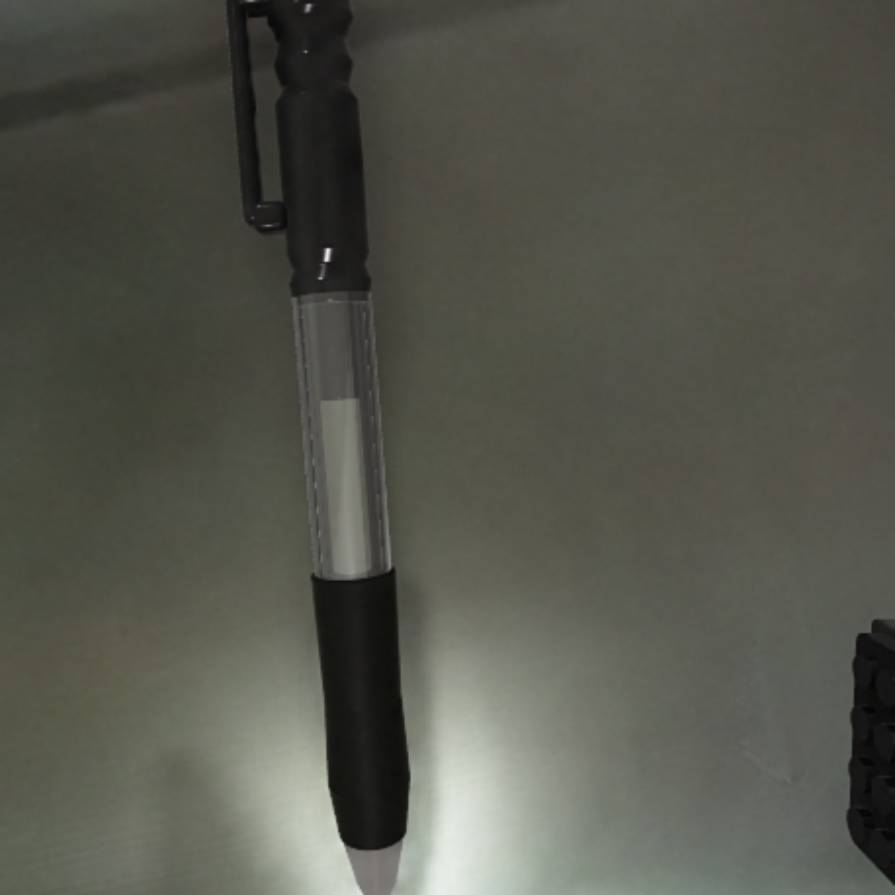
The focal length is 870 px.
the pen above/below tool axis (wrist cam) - up 48 millimeters
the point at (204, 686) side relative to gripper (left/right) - left
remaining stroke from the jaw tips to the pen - 19 millimeters
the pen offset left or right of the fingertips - left 5 millimeters
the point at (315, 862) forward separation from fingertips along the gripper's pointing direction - 30 millimeters
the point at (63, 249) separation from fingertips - 74 millimeters
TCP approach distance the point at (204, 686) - 30 millimeters
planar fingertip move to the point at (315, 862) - left 8 millimeters and down 41 millimeters
